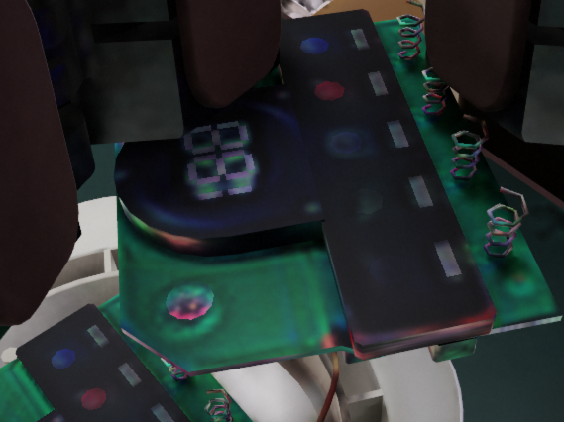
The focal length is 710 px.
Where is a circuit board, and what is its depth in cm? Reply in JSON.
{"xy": [280, 239], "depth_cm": 11.8}
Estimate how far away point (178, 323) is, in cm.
10.9
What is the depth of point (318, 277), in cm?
11.5
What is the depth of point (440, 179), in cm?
12.8
